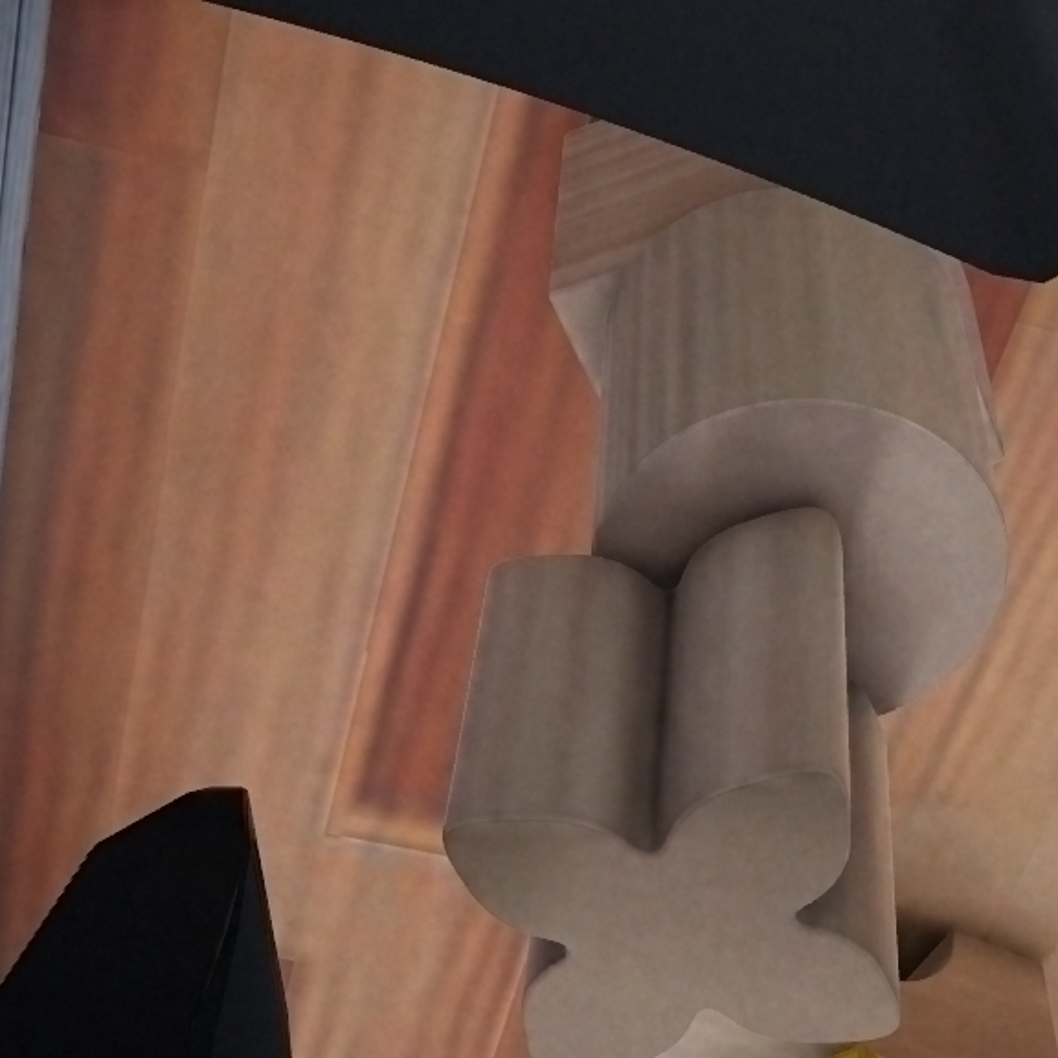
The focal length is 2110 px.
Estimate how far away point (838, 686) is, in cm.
12.7
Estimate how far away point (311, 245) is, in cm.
23.0
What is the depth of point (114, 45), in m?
0.22
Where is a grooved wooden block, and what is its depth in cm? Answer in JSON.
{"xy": [752, 781], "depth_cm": 12.1}
